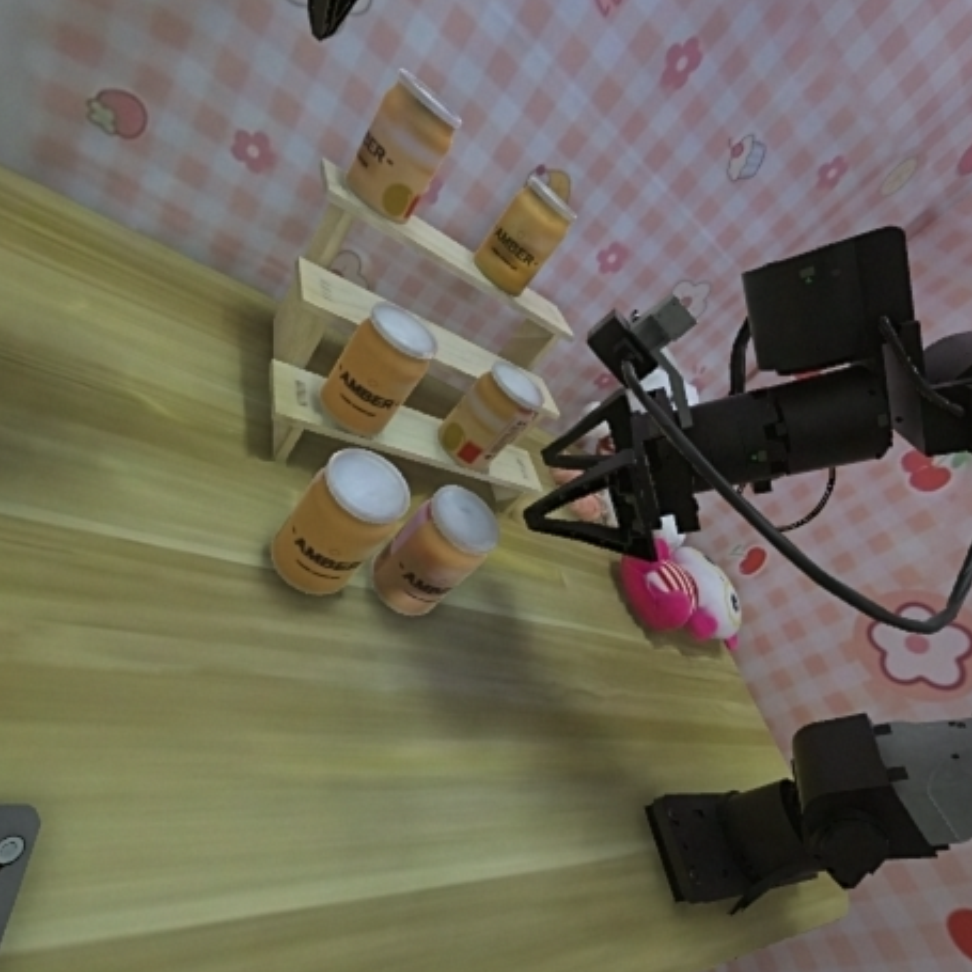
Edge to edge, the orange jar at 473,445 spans 6.0 cm.
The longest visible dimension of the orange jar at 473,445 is 11.0 cm.
